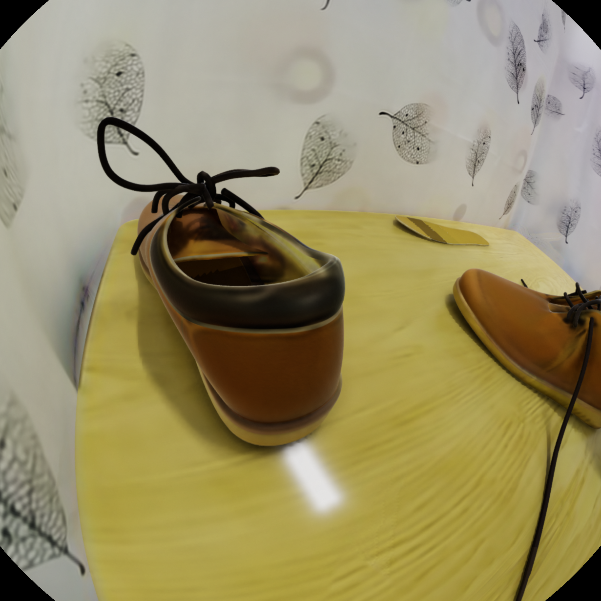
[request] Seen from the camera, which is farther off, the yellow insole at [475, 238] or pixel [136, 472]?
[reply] the yellow insole at [475, 238]
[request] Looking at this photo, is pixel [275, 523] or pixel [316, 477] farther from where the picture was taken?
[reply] pixel [316, 477]
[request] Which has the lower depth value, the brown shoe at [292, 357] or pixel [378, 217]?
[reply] the brown shoe at [292, 357]
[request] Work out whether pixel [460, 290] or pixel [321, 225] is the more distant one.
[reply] pixel [321, 225]
